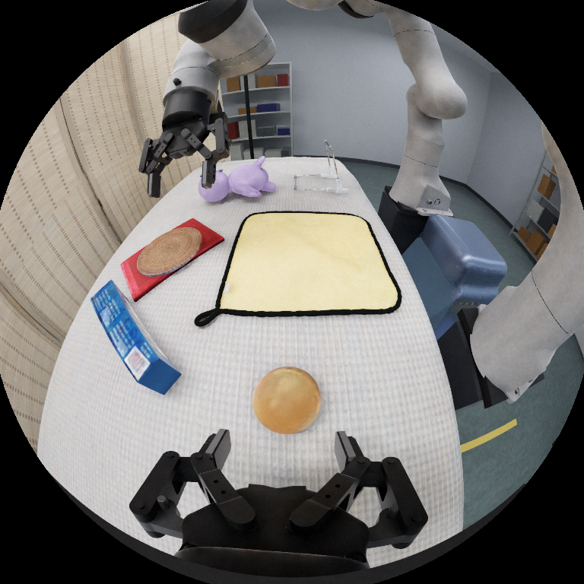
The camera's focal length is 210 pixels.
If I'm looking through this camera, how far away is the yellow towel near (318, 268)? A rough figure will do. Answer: Around 34 centimetres
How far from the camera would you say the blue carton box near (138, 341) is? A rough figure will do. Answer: Around 20 centimetres
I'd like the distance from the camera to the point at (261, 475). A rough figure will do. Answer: Around 16 centimetres
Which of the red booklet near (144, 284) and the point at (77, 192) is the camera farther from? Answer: The point at (77, 192)
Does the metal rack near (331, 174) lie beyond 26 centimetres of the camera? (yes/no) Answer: Yes
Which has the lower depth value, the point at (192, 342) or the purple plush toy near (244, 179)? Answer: The point at (192, 342)
